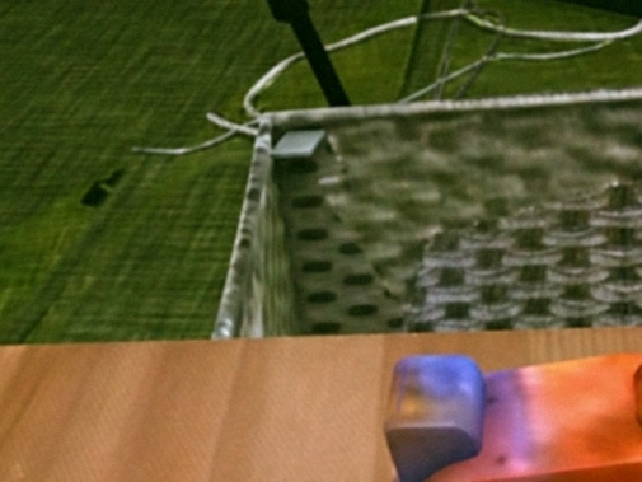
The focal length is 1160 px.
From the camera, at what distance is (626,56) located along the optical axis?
66.51 inches

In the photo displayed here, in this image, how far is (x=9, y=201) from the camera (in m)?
1.480

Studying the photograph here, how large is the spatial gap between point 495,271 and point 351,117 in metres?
0.157

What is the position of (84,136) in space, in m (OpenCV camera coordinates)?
(-0.324, -0.144, 1.627)

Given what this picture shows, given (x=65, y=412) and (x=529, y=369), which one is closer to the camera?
(x=529, y=369)

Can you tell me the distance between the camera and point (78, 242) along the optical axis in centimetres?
137.2

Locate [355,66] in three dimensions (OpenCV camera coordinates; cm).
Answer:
(5.3, -26.4, 175.4)

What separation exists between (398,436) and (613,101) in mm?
580

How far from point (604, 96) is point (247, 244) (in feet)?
0.894

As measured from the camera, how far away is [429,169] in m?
0.779

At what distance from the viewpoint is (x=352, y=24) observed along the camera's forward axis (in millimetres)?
1911

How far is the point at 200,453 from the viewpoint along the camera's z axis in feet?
1.025

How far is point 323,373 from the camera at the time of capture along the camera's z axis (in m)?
0.337

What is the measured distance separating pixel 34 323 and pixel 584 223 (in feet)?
2.151

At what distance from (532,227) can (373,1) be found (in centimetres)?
126.9

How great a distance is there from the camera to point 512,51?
174.7 centimetres

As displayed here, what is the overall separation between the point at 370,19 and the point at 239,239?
135.5 cm

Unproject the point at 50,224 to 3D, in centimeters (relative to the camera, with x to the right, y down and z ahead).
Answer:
(-32.2, -2.0, 141.7)

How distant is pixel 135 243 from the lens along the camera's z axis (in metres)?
1.356
